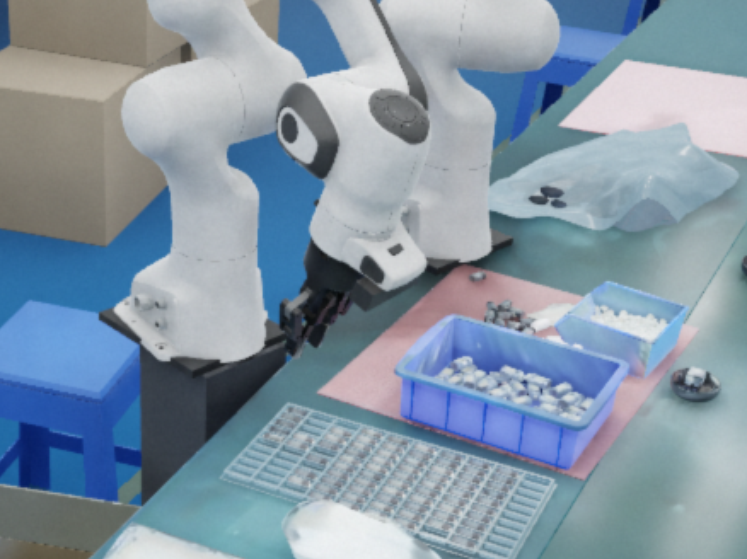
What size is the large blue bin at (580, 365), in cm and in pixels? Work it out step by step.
Physical span ≈ 25.0 cm
Edge pixels: (404, 354), (607, 419)
Apparent span = √((607 − 404)² + (419 − 354)²) = 213 px
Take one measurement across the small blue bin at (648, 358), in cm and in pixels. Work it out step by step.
Physical span ≈ 14.1 cm
Edge pixels: (571, 310), (675, 346)
Apparent span = √((675 − 571)² + (346 − 310)²) = 110 px
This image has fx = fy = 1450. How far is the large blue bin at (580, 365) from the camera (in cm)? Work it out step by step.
Depth = focal length × physical span ÷ apparent span = 1450 × 25.0 ÷ 213 = 170.2 cm
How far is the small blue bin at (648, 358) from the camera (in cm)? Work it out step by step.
Depth = focal length × physical span ÷ apparent span = 1450 × 14.1 ÷ 110 = 185.9 cm
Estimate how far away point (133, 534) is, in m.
1.529
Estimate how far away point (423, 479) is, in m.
1.635
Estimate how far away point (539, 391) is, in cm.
180.1
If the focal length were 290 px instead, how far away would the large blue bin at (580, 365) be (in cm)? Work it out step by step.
Depth = focal length × physical span ÷ apparent span = 290 × 25.0 ÷ 213 = 34.0 cm
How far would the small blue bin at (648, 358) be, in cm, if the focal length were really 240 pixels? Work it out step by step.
Depth = focal length × physical span ÷ apparent span = 240 × 14.1 ÷ 110 = 30.8 cm
